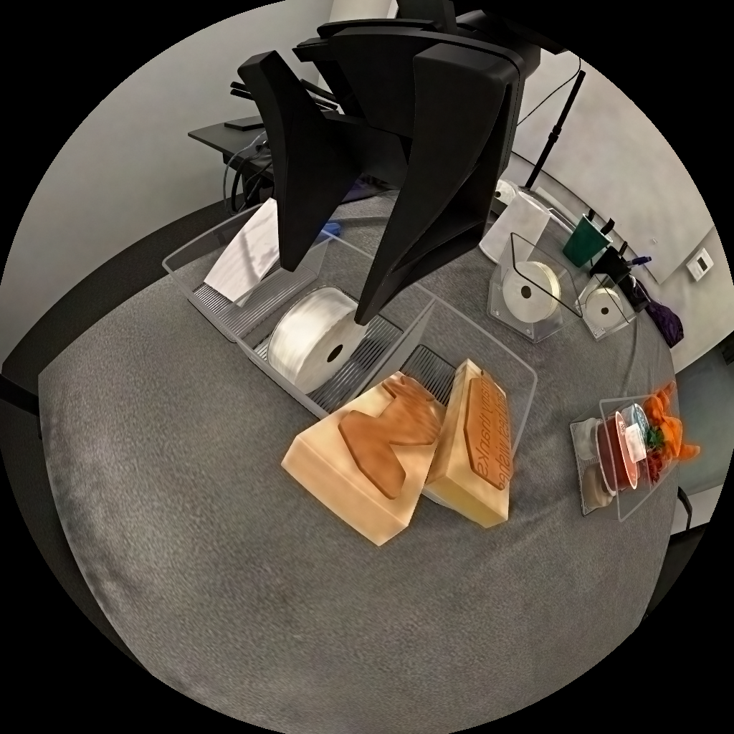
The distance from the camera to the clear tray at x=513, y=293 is 235mm.
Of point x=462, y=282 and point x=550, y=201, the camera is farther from point x=550, y=201.
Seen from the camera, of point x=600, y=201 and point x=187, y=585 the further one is point x=600, y=201.
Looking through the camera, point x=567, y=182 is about 632mm away.
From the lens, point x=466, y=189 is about 80mm away.
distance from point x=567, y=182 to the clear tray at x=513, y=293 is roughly 1023mm
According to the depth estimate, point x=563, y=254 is 474mm from the camera.
